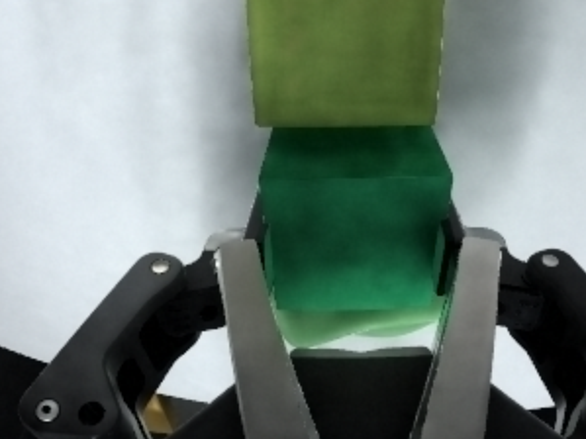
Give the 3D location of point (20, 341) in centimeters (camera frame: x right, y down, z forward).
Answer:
(-24.3, 12.0, 34.1)

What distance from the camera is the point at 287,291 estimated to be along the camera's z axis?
14.6 centimetres

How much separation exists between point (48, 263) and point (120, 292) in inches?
7.94

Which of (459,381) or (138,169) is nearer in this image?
(459,381)

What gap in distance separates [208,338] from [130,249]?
81mm

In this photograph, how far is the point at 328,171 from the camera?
4.76 inches

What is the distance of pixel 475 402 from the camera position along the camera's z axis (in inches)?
2.67

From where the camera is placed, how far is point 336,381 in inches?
3.39

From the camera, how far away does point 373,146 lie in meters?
0.13

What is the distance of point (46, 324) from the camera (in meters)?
0.31

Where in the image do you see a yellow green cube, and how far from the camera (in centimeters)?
(383, 34), 10.9 centimeters

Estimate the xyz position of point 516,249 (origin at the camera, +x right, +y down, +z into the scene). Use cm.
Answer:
(11.9, 2.0, 21.9)

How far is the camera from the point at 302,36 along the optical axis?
0.367 feet

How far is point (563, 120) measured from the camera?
17.1 centimetres

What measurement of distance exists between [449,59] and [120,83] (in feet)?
0.47

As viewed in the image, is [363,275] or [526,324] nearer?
[526,324]

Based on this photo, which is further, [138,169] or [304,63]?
[138,169]

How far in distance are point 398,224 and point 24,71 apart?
0.19 meters
